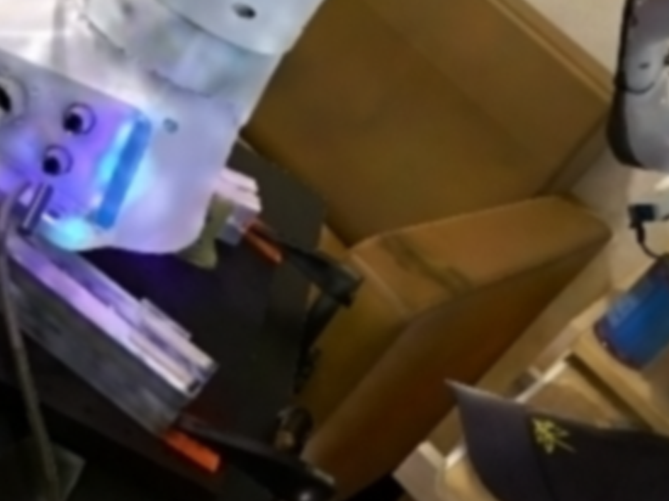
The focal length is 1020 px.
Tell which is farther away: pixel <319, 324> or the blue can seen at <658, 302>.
blue can seen at <658, 302>
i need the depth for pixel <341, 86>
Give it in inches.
64.9
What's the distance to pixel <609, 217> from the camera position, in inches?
64.7
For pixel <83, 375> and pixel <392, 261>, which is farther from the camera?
pixel <392, 261>
